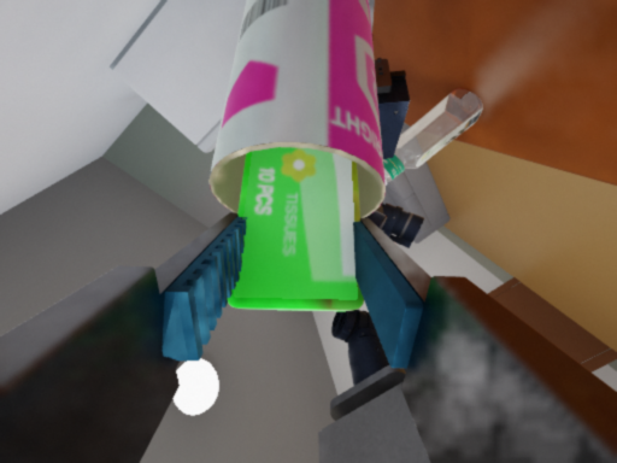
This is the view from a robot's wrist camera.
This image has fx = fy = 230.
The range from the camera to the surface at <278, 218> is 3.2 in.
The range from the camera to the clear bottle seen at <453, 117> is 15.0 in.
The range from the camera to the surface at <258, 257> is 3.0 in.
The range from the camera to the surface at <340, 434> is 14.4 in.
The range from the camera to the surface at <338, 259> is 3.0 in.
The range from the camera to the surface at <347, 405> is 16.2 in.
